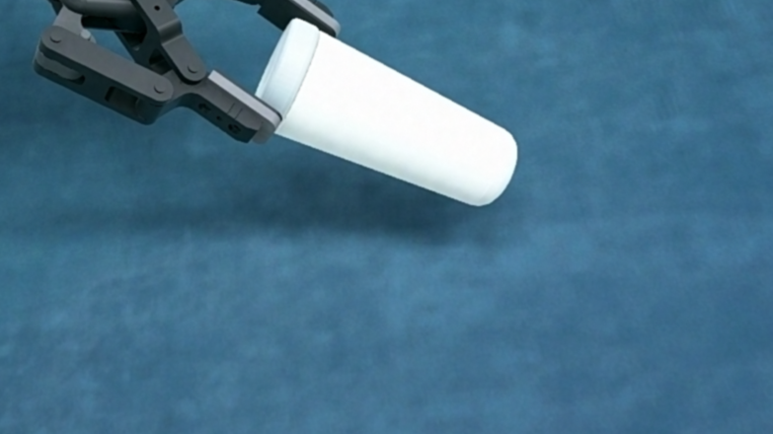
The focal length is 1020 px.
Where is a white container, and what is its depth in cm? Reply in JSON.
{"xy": [339, 89], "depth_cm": 45.0}
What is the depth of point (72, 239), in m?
0.533
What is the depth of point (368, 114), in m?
0.453
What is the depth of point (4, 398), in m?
0.479
